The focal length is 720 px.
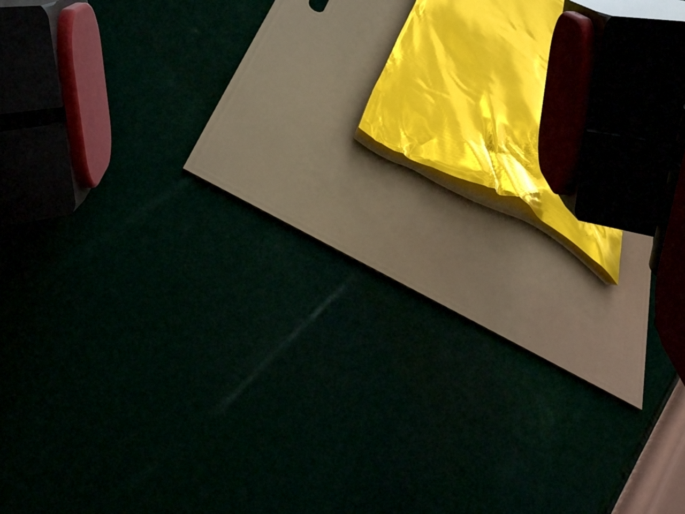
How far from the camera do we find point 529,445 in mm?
213

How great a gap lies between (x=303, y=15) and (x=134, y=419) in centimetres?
14.5

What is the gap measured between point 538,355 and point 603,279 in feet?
0.149

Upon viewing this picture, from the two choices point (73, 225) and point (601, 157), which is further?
point (73, 225)

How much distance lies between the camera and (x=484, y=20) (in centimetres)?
27.4

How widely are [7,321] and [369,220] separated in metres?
0.104

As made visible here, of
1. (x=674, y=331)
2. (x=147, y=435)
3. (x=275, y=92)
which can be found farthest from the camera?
(x=275, y=92)

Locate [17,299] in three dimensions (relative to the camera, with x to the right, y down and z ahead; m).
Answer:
(-0.076, 0.010, 0.167)

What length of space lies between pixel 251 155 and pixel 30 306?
75mm

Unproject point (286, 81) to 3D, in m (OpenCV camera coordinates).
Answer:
(-0.018, -0.056, 0.227)

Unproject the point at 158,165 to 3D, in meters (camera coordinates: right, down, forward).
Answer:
(-0.051, -0.025, 0.197)

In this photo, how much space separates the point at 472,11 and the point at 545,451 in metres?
0.163

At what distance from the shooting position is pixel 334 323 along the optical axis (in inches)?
7.92

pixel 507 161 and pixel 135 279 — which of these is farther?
pixel 507 161

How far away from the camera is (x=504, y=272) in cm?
23.4

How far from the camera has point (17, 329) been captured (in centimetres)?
16.5

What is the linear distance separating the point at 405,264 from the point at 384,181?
0.029 meters

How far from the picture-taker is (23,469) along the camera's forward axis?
0.154 meters

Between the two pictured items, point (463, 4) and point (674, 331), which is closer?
point (674, 331)

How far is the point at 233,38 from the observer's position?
22.7 cm

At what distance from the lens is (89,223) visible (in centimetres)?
18.2

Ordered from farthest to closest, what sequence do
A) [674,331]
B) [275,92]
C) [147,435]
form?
[275,92], [147,435], [674,331]

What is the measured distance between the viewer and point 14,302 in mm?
167
